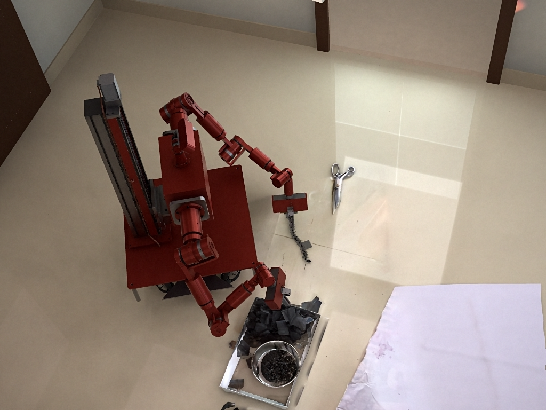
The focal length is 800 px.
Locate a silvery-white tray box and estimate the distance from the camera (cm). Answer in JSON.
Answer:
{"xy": [234, 370], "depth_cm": 342.6}

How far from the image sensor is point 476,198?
3840mm

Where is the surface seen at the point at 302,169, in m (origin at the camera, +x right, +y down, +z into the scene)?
(0.147, -0.179, 4.028)

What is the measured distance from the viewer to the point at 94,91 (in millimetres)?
4466

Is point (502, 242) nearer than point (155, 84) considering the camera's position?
Yes

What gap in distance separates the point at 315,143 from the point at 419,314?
3.576ft

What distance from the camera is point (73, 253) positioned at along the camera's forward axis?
12.615 feet

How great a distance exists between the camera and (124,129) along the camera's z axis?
9.834 ft

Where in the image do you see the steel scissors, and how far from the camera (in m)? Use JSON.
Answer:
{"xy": [336, 198], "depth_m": 3.891}

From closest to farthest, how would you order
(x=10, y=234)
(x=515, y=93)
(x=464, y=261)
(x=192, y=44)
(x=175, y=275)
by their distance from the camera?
(x=175, y=275) → (x=464, y=261) → (x=10, y=234) → (x=515, y=93) → (x=192, y=44)

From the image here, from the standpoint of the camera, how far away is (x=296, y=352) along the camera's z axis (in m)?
3.400

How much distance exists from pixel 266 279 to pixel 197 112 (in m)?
0.834

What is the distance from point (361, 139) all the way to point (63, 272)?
5.332ft

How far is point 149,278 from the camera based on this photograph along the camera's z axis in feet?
11.179

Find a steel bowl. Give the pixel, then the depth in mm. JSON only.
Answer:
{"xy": [280, 345], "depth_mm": 3447}

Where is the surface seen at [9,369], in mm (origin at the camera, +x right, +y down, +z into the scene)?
(-1161, 726, 3518)

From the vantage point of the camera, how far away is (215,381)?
3407 mm

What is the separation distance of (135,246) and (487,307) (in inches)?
61.67

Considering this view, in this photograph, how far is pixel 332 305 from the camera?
3573mm

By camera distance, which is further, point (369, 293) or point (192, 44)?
point (192, 44)
